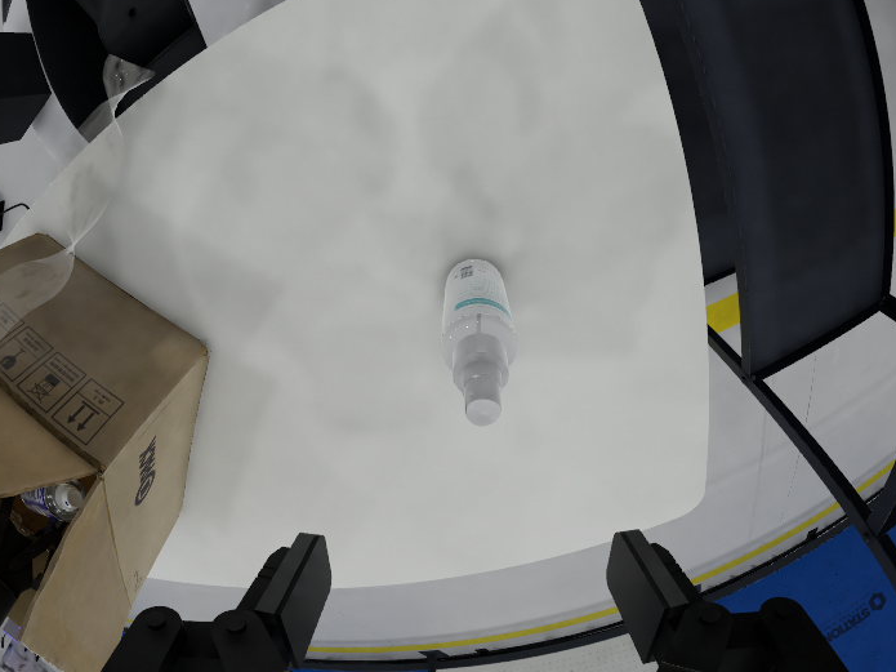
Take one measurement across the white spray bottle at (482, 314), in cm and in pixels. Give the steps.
Real size ≈ 3.6 cm
Opposite edges: (442, 317), (510, 313)
Size in pixels = √((510 - 442)² + (317 - 313)²) = 68 px
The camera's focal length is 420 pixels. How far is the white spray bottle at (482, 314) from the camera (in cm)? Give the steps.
Depth = focal length · real size / size in pixels = 420 · 3.6 / 68 = 22.2 cm
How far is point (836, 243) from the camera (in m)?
0.493
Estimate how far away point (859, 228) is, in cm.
48.0
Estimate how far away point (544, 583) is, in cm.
148.2
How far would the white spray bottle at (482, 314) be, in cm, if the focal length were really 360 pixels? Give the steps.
Depth = focal length · real size / size in pixels = 360 · 3.6 / 68 = 19.1 cm
